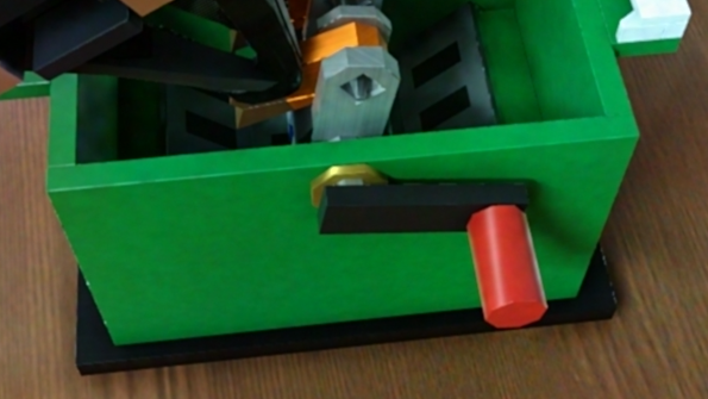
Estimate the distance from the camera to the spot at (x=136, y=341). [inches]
15.3 inches
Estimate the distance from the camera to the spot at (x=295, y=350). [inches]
15.6 inches
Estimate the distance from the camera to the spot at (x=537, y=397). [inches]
15.4 inches
